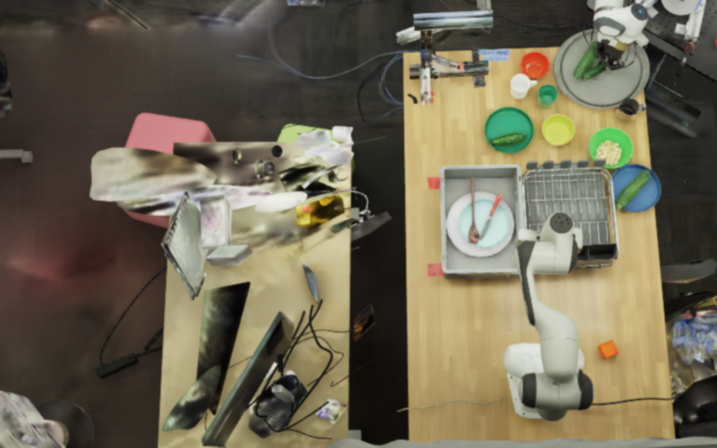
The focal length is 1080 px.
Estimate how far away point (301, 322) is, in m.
3.873
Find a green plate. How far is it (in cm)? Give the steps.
Pixel: (499, 124)
Endpoints: (492, 113), (526, 147)
Size in the image = √((526 − 492)² + (147 − 113)²) = 48 px
Actual size ≈ 18.4 cm
Distance = focal length × actual size / size in the image = 1080 × 18.4 / 48 = 414.0 cm
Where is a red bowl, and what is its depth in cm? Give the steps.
Pixel: (533, 66)
Endpoints: (525, 55), (545, 75)
Size in the image = √((545 − 525)² + (75 − 55)²) = 28 px
Actual size ≈ 11.1 cm
Distance = focal length × actual size / size in the image = 1080 × 11.1 / 28 = 428.1 cm
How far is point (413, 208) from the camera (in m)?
3.986
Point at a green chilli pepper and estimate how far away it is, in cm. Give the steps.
Pixel: (500, 142)
Endpoints: (492, 143), (527, 136)
Size in the image = √((527 − 492)² + (143 − 136)²) = 36 px
Actual size ≈ 13.5 cm
Distance = focal length × actual size / size in the image = 1080 × 13.5 / 36 = 405.0 cm
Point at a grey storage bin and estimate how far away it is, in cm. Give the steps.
Pixel: (455, 177)
Endpoints: (481, 165), (483, 277)
Size in the image = √((483 − 481)² + (277 − 165)²) = 112 px
Actual size ≈ 40.7 cm
Distance = focal length × actual size / size in the image = 1080 × 40.7 / 112 = 392.5 cm
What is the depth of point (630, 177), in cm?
396.0
